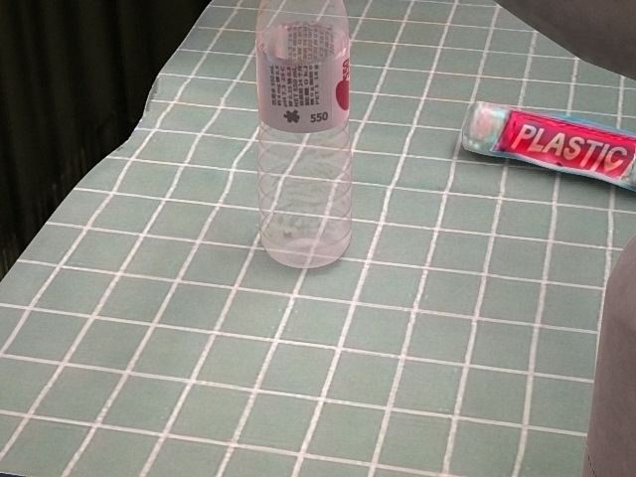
- What's the camera's distance to the clear plastic water bottle @ 314,200? I need it in centimeters.
- 83.5cm
- Of the surface at 332,444 and the surface at 624,264, which sits deeper in the scene?
- the surface at 332,444
- Taking depth into account, what's the distance between the clear plastic water bottle @ 314,200 and the surface at 203,207? I need it in centimeters.
- 13.0cm
- how far is the surface at 575,310 from the surface at 630,137 in real life
I need it in centimeters.
- 16.7cm
